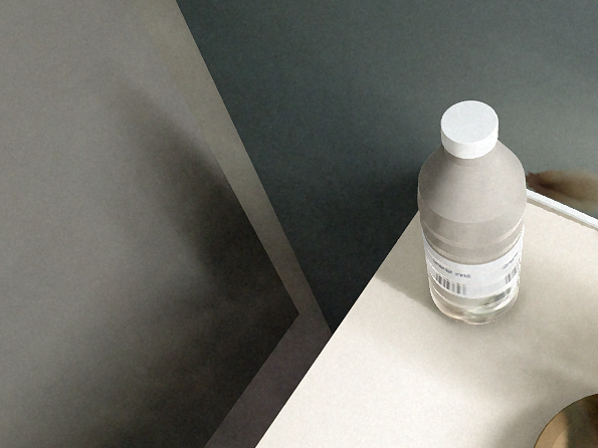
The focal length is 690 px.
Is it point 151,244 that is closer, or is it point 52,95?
point 52,95

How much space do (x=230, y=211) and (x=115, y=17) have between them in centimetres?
38.8

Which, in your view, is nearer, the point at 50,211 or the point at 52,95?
the point at 52,95

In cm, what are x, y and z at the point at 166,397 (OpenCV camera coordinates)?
(-21.4, 28.0, 111.4)

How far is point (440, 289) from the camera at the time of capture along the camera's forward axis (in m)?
0.497

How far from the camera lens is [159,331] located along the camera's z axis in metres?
1.023

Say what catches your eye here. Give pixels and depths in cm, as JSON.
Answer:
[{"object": "water bottle", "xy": [481, 194], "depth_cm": 39.1}]

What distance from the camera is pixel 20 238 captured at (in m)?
0.741

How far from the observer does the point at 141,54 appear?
0.775m

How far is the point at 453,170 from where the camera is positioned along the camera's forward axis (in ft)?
1.275

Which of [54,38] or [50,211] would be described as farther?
[50,211]

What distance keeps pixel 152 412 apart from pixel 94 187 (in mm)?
455

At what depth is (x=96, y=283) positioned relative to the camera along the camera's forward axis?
0.869 m

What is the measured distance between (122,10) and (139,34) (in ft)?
0.124

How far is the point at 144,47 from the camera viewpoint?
77.4cm

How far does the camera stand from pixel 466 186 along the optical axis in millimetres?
389

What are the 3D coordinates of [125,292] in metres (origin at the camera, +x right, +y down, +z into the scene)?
(-0.232, 0.092, 0.922)

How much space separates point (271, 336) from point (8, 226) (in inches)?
27.49
